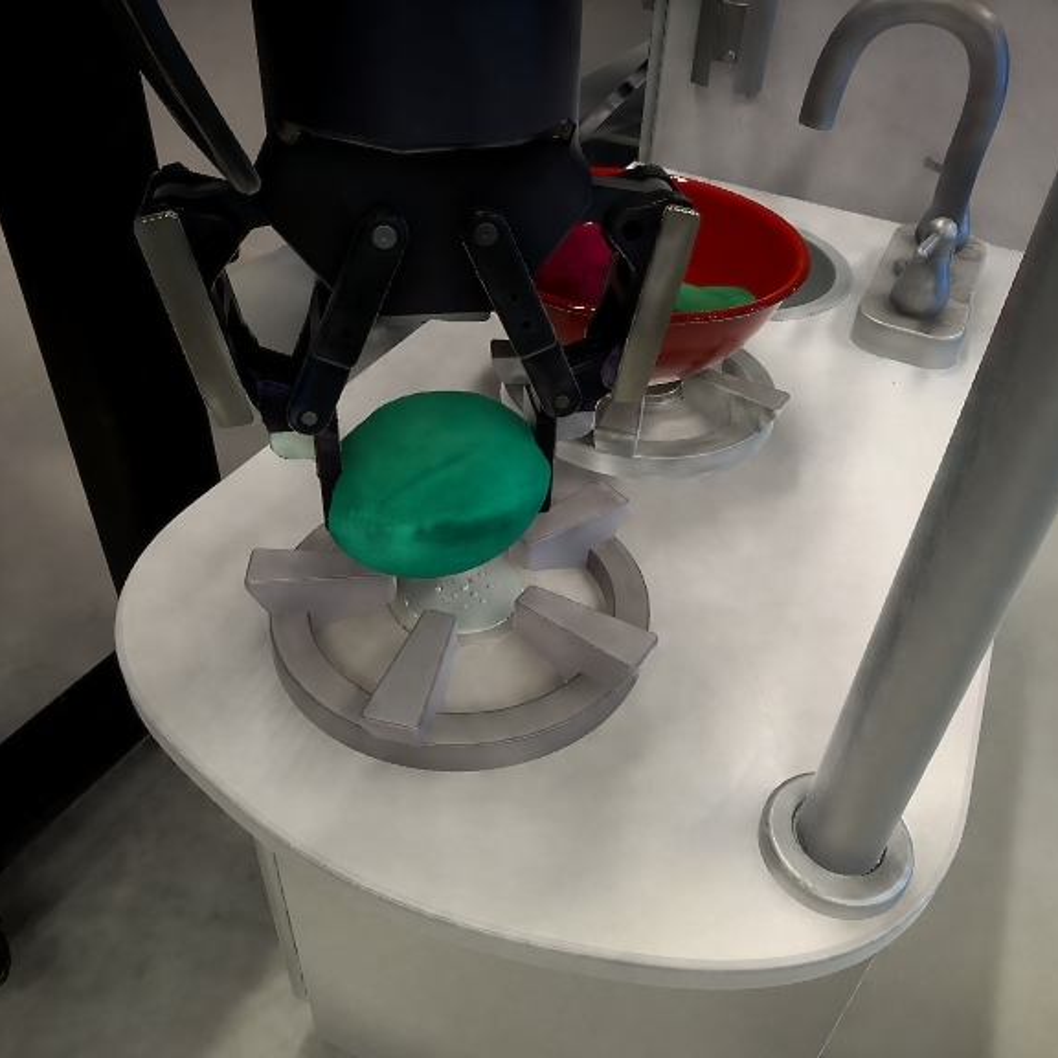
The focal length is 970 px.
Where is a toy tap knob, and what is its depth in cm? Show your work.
Location: (924, 300)
Edge pixels: (909, 317), (955, 224)
Size in the image = √((955 - 909)² + (317 - 224)²) = 104 px
Actual size ≈ 5.1 cm
Distance = focal length · actual size / size in the image = 970 · 5.1 / 104 = 47.6 cm
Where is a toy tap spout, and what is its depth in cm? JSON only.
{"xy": [963, 175], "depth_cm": 51.8}
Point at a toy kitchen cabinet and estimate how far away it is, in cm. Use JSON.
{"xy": [292, 959], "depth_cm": 58.3}
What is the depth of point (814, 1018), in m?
0.384
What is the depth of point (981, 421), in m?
0.186
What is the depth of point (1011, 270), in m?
0.623
